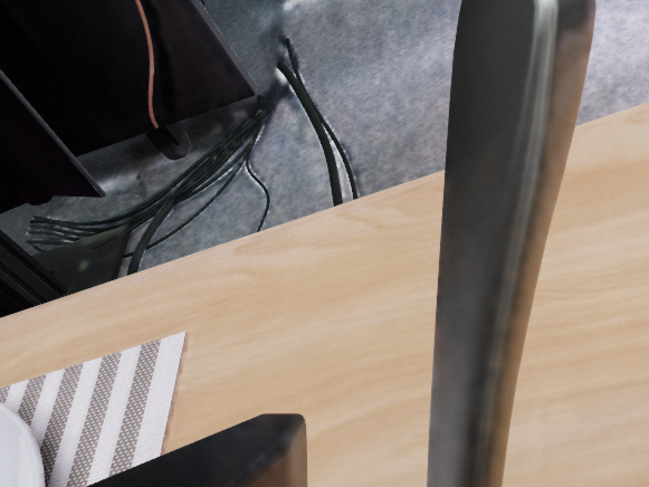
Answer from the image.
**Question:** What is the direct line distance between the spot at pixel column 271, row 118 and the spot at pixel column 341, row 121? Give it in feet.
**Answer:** 0.6 feet

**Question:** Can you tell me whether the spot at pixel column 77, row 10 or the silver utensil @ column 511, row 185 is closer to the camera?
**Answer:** The silver utensil @ column 511, row 185

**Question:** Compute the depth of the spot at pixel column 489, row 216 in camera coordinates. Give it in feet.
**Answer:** 0.3 feet

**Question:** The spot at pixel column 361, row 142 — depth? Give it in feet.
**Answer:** 5.0 feet

